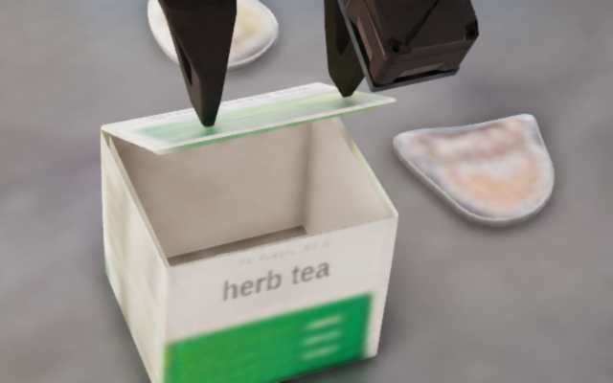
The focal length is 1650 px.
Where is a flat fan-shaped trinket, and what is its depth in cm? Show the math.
Location: (498, 166)
Edges: (423, 183), (552, 164)
Size in the image = √((552 − 423)² + (183 − 164)²) = 130 px
Real size ≈ 5.6 cm
Distance from the camera = focal length × real size ÷ size in the image = 1650 × 5.6 ÷ 130 = 71.1 cm
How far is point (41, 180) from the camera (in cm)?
67.2
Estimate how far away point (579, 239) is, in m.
0.664
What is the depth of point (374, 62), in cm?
42.2
